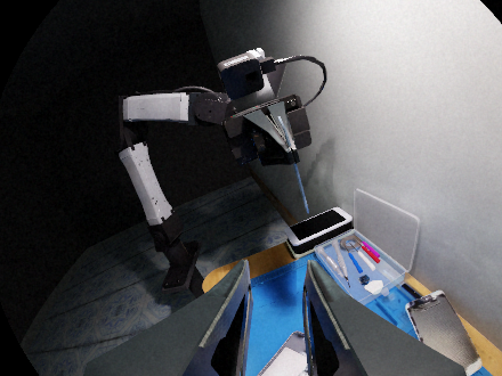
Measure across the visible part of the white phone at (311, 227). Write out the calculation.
Real size ≈ 15.0 cm
Endpoints: (288, 238), (347, 213)
Apparent size = sqrt((347 - 288)^2 + (238 - 213)^2) = 64 px
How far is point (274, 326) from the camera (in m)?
0.30
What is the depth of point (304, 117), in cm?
24.1
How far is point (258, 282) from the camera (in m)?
0.40
